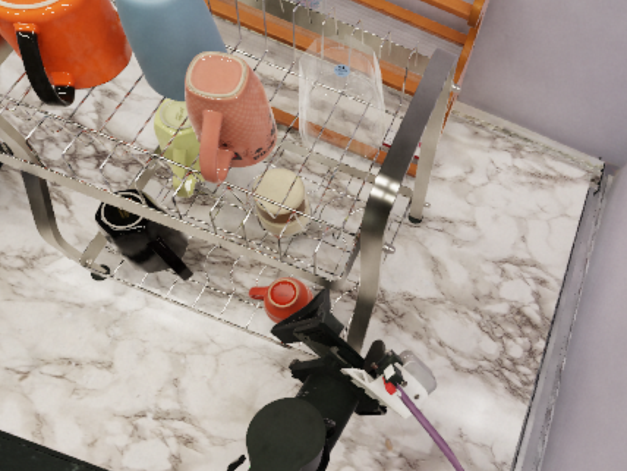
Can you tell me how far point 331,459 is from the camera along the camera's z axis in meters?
0.719

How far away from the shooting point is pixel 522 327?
756 millimetres

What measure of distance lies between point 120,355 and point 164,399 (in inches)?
3.43

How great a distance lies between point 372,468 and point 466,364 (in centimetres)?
19.7

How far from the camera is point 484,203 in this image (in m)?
0.840

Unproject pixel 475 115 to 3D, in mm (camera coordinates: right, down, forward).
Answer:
(314, -226, 921)

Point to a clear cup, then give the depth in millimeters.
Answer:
(340,134), 463 millimeters

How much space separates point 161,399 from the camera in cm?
77.4

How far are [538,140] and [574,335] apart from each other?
0.370m

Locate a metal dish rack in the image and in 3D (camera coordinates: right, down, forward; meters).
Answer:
[425, 123], at (0.100, -0.093, 0.423)

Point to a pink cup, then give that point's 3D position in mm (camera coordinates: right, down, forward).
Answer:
[232, 132], at (-54, -84, 460)

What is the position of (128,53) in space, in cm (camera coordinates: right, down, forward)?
(-15.4, -16.8, 55.0)

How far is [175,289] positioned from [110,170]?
22.1 cm

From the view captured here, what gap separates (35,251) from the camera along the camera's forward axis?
86.9 centimetres

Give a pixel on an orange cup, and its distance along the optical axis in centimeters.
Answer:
(52,28), 48.3 centimeters

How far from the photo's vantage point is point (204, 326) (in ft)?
2.644

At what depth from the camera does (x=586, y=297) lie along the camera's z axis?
77.5 centimetres

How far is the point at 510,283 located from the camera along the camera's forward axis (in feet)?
2.571
